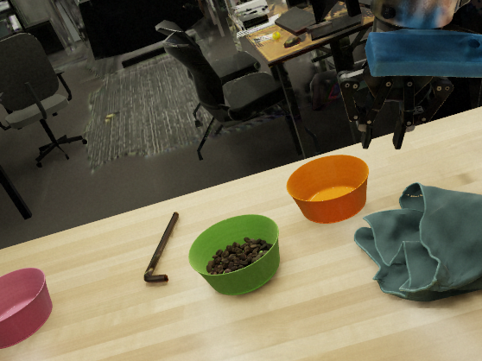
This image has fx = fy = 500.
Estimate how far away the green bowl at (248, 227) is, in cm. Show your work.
True size ≈ 11.8 cm
Edge pixels: (188, 256), (278, 253)
Size in the image = √((278 - 188)² + (256 - 253)²) = 90 px
Distance = focal length × true size / size in the image = 500 × 11.8 / 90 = 65.6 cm
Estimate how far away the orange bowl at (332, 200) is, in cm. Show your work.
True size ≈ 11.4 cm
Edge pixels: (286, 189), (367, 189)
Size in the image = 367 - 286 = 81 px
Distance = focal length × true size / size in the image = 500 × 11.4 / 81 = 70.4 cm
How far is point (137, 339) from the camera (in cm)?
60.1
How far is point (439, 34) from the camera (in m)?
0.490
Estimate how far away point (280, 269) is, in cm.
63.9
